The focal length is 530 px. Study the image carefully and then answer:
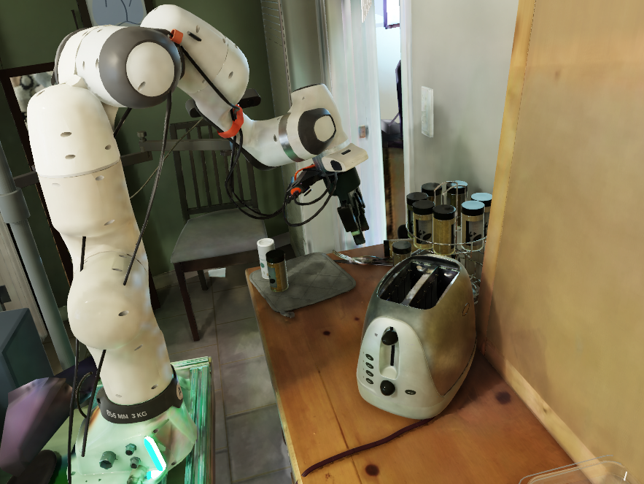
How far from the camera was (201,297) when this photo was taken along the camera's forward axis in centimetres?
293.7

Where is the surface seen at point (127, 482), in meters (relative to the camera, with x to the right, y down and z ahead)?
(-0.320, 0.395, 0.888)

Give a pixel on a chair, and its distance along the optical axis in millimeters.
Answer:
[221,234], 2490 millimeters

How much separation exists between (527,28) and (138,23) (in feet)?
7.330

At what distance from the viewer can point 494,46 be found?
0.990 m

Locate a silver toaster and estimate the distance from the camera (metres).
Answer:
(421, 316), 0.816 metres

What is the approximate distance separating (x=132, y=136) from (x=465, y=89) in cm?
203.5

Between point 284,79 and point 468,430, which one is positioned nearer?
point 468,430

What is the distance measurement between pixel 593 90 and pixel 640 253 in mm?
207

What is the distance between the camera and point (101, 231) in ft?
2.455

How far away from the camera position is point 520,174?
81.7 centimetres

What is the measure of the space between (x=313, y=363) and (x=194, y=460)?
27.0 cm

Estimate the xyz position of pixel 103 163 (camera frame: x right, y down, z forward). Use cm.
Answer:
(-29.5, -10.7, 71.1)

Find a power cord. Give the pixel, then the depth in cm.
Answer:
[329,460], 80.3 cm

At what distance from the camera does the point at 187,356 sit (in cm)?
248.9

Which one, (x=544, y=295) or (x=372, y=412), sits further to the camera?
(x=372, y=412)

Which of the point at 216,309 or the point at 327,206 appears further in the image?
the point at 216,309

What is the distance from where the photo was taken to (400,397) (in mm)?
847

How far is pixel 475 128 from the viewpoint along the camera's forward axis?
1125 mm

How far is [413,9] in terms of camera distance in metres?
1.279

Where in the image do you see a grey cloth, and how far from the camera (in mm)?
(314, 283), 1262 mm
